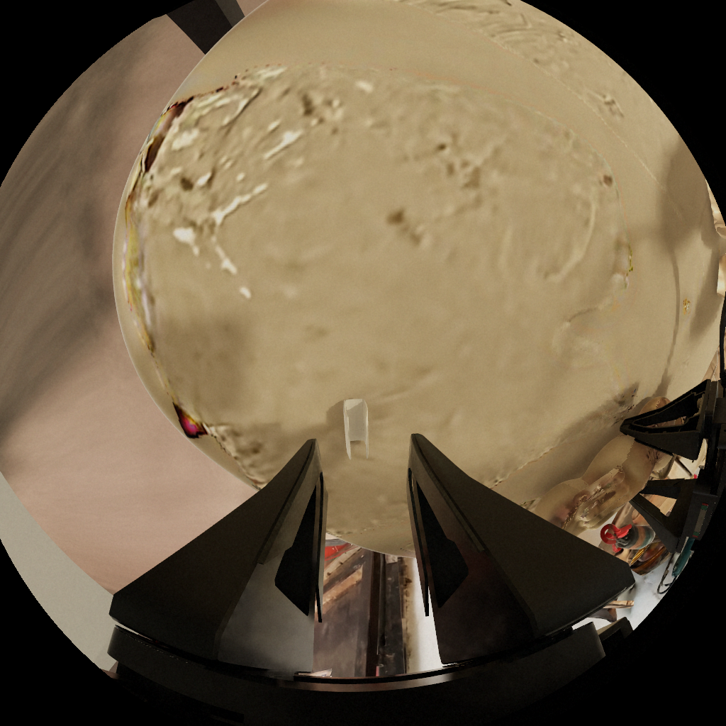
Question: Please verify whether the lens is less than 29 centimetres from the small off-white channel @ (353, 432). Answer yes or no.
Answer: Yes

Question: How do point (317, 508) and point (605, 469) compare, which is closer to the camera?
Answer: Point (317, 508) is nearer.

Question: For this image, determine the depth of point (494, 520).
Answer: Depth: 4.3 centimetres.

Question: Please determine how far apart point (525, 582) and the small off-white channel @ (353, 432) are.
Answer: Approximately 10.8 centimetres.

